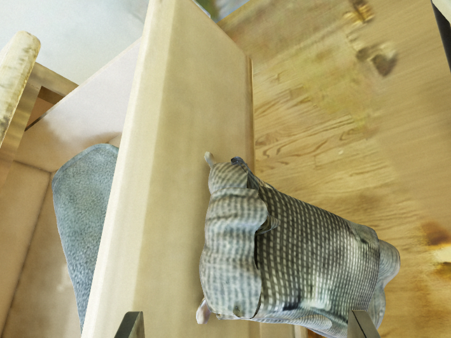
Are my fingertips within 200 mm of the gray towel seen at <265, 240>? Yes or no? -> yes
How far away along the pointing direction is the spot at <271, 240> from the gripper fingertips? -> roughly 87 mm
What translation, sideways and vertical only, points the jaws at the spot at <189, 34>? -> left by 49 mm, up by 148 mm
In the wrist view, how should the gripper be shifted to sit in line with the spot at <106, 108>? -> left by 190 mm, up by 69 mm
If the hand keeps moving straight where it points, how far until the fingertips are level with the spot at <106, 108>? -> roughly 323 mm
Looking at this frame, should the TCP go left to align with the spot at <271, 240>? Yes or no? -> no
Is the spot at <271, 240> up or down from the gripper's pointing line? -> down
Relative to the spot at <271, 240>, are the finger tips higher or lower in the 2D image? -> lower
